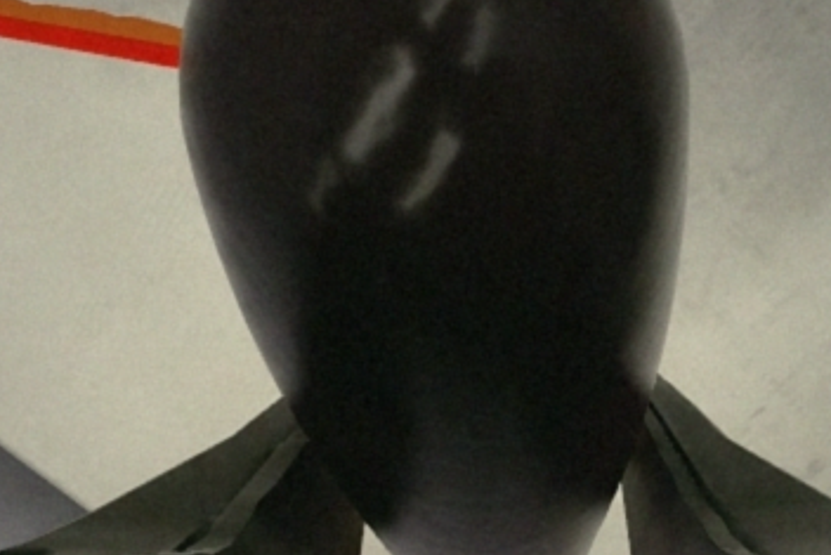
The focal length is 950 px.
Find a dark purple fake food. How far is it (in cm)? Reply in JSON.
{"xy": [482, 303], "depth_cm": 7.2}
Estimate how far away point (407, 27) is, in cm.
6.0
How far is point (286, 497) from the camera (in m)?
0.098
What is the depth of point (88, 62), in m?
0.372
